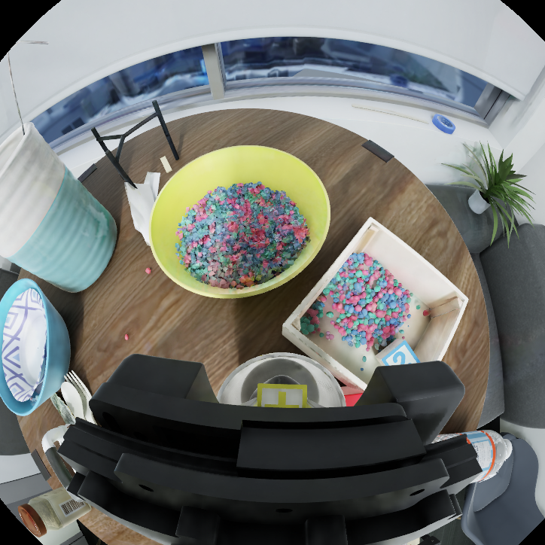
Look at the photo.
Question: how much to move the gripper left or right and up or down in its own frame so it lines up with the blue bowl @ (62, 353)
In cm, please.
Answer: It's 25.9 cm to the left and 2.7 cm down.

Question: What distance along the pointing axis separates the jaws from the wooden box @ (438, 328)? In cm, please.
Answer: 7.4 cm ahead.

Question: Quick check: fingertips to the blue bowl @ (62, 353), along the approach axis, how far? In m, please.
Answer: About 0.046 m.

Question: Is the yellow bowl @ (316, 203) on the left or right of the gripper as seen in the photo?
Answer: Right, judging by the image.

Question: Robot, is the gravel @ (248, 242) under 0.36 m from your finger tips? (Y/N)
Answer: Y

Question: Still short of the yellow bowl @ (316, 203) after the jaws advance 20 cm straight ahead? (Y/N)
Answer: N

